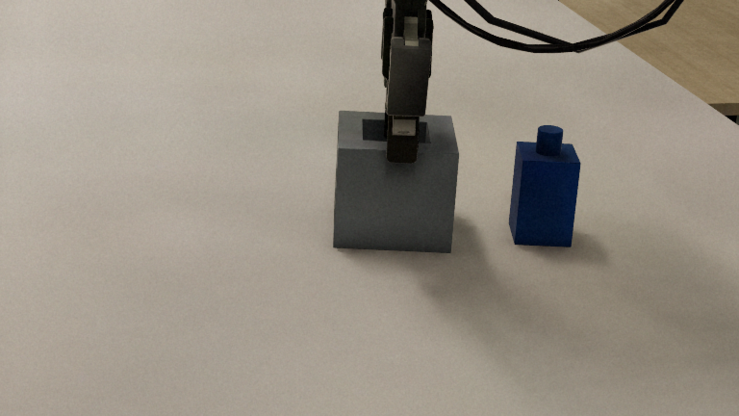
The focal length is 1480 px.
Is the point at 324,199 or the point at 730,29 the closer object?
the point at 324,199

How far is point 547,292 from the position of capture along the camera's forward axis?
1.074 metres

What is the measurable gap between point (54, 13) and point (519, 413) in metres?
0.988

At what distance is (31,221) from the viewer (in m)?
1.140

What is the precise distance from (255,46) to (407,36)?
0.634 m

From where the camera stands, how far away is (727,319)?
104.8cm

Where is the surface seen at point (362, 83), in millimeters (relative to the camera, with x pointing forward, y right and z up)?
(1526, -7, 128)

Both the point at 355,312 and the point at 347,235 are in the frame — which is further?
the point at 347,235

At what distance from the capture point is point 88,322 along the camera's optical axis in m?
0.988

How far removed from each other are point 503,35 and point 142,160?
1.964 ft

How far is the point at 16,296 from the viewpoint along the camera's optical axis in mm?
1019

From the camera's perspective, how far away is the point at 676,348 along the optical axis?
100.2 centimetres

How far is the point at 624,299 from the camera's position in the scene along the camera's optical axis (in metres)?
1.069

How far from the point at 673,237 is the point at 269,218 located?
12.67 inches

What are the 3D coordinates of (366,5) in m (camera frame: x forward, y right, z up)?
(1.832, -0.004, 0.250)

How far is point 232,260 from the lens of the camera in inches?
43.09

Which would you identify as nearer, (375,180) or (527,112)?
(375,180)
